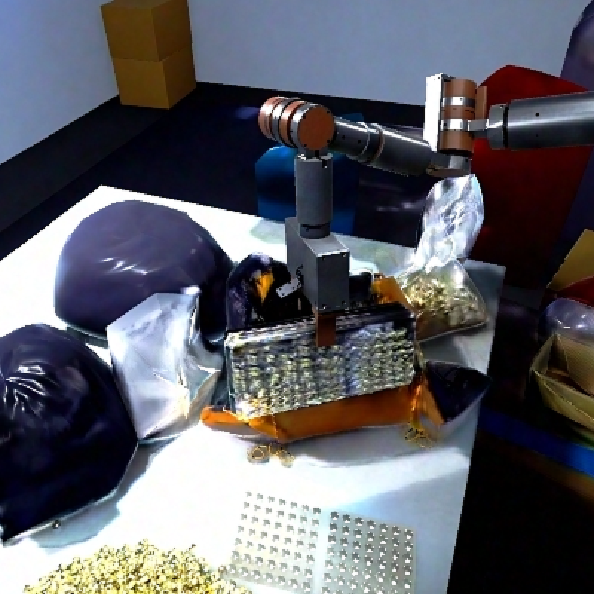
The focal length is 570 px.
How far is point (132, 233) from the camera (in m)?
1.240
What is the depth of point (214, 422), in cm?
104.7
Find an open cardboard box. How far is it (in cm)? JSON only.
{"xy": [582, 379], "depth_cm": 127.8}
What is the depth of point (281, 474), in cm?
96.4
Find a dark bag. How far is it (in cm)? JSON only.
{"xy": [23, 461], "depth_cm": 86.8}
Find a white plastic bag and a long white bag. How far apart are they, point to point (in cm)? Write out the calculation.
White plastic bag: at (144, 340), depth ≈ 107.9 cm
Long white bag: at (461, 210), depth ≈ 132.9 cm
Difference across the image ≈ 74.6 cm
Depth difference = 132.9 - 107.9 = 25.0 cm
Total distance = √(difference across the image² + depth difference²) = √(74.6² + 25.0²) = 78.7 cm
